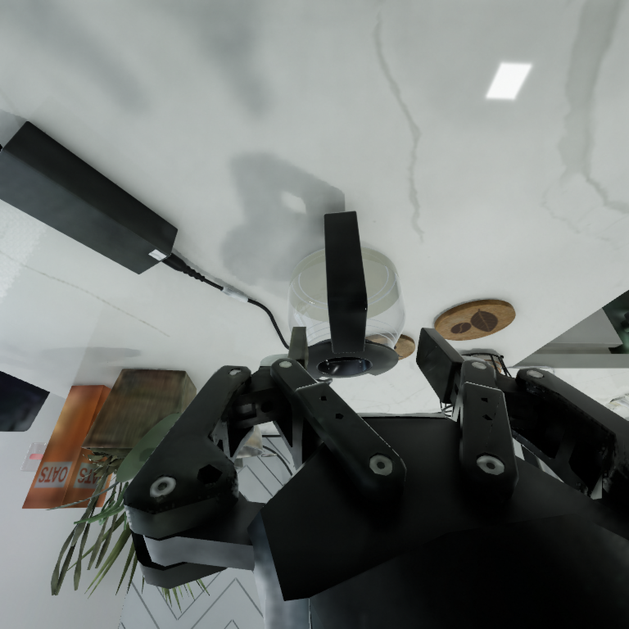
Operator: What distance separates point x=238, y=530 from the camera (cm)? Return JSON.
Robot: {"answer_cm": 6.9}
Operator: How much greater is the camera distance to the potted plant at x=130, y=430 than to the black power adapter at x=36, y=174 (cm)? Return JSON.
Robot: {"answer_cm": 30.1}
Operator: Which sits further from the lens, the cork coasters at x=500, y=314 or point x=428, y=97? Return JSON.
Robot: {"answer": "cork coasters at x=500, y=314"}
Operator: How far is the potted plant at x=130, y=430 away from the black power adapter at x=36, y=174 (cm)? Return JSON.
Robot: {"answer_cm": 42.3}
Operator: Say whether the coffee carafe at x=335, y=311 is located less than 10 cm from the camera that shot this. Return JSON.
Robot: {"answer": false}
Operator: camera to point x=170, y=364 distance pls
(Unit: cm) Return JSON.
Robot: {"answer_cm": 54.4}
